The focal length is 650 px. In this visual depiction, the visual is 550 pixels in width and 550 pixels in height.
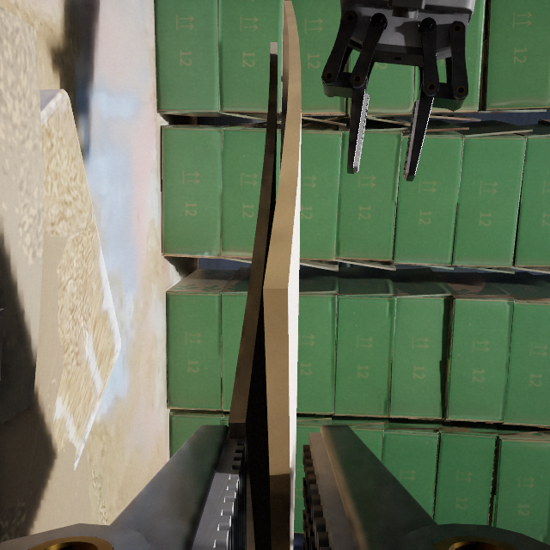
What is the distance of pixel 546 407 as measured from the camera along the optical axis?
0.988 m

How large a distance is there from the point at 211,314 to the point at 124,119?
35.5 centimetres

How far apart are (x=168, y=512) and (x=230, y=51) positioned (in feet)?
2.943

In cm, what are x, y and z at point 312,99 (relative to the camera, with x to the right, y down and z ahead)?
(5.3, -24.8, 91.7)

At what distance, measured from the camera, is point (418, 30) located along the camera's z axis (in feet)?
1.528

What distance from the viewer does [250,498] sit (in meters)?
0.111

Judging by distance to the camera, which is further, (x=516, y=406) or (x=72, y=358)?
(x=516, y=406)

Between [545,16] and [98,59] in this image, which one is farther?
[545,16]

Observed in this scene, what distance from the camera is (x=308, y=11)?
88.9 cm

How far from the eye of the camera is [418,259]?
0.978 meters

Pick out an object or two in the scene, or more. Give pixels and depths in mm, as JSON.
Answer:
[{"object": "green carton", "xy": [180, 216], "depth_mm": 971}]

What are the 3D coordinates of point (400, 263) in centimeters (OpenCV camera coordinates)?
(18.9, -1.8, 98.3)

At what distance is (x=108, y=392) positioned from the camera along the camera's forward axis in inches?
29.81

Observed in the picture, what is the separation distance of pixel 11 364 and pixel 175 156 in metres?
0.631

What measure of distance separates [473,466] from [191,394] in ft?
1.536

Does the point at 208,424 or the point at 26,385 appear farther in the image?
the point at 208,424

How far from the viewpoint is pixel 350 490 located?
0.073 metres

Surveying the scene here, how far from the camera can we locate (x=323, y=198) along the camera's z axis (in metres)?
0.959
